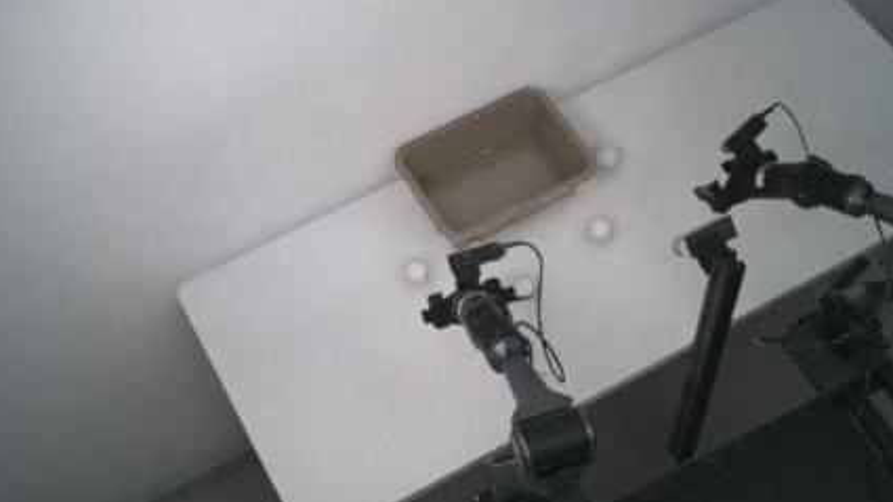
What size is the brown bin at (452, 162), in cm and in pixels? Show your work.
Real size ~ 30.5 cm
Edges: (420, 203), (571, 128)
Size in pixels = sqrt((571 - 420)**2 + (203 - 128)**2) = 169 px
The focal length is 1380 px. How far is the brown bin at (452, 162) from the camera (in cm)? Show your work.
Depth = focal length * real size / size in pixels = 1380 * 30.5 / 169 = 249.1 cm
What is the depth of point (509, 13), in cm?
232.0
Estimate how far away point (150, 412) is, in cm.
269.2
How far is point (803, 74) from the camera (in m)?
2.61
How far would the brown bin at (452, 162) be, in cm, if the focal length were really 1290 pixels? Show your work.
Depth = focal length * real size / size in pixels = 1290 * 30.5 / 169 = 232.8 cm
